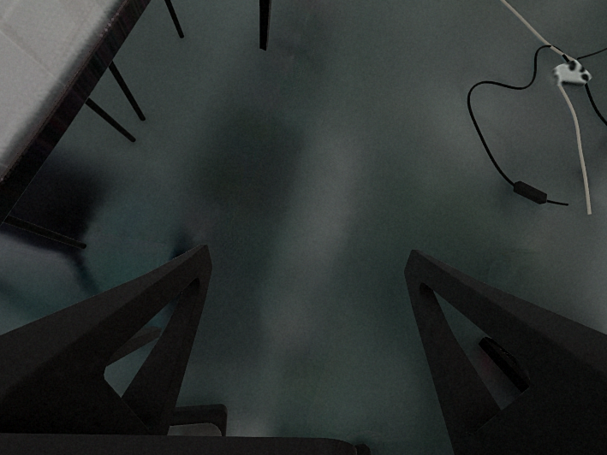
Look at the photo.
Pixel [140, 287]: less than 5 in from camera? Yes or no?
Yes
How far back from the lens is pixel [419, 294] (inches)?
4 in
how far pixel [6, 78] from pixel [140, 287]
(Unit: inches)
5 in
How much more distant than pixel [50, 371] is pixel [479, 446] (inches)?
1 in
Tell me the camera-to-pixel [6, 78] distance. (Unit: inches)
4 in
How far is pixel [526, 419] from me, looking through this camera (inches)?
2 in
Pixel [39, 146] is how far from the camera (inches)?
4 in
